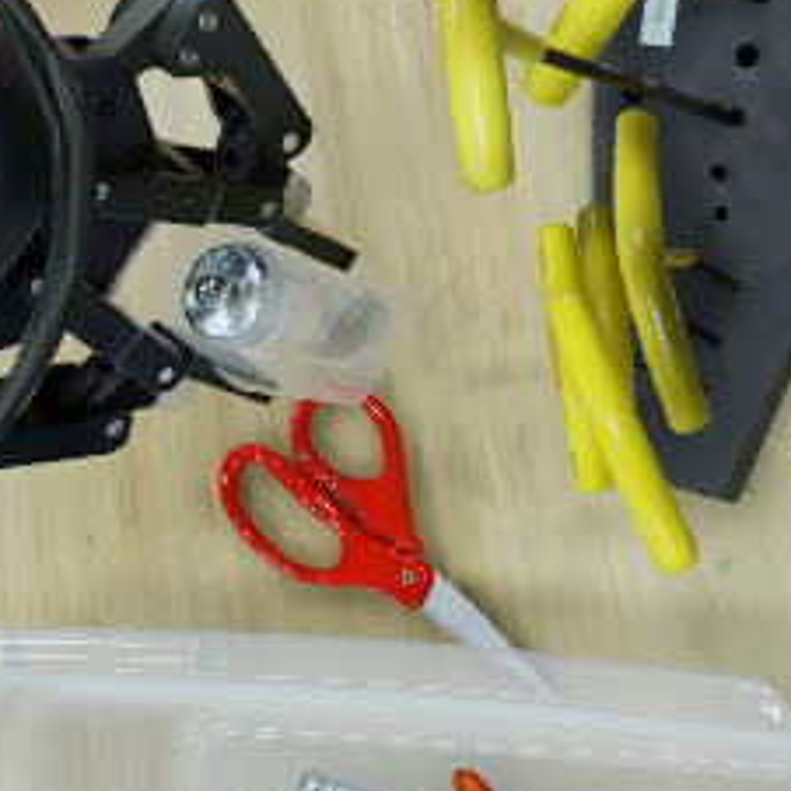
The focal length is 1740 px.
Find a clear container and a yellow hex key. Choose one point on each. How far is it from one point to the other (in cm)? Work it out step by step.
Clear container: pixel (355, 355), depth ≈ 51.7 cm
Yellow hex key: pixel (656, 526), depth ≈ 45.2 cm
Difference across the image ≈ 9.6 cm
Depth difference = 51.7 - 45.2 = 6.5 cm
Distance = sqrt(difference across the image^2 + depth difference^2) = sqrt(9.6^2 + 6.5^2) = 11.6 cm
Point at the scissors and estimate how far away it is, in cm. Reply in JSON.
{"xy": [397, 572], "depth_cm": 62.7}
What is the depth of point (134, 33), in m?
0.413
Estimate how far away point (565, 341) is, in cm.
45.7
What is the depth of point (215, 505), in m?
0.664
